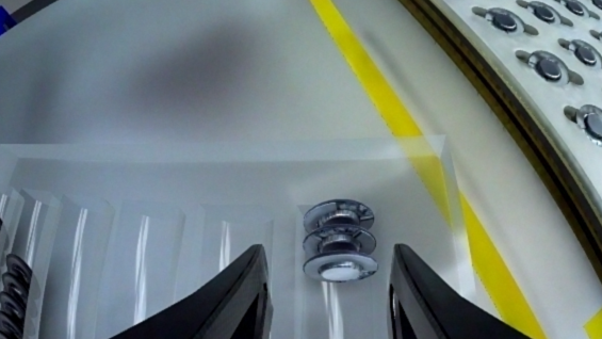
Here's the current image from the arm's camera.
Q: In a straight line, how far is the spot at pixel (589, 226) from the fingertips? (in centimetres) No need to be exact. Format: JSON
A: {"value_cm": 15}
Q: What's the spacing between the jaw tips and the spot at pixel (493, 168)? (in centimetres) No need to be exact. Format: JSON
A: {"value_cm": 13}
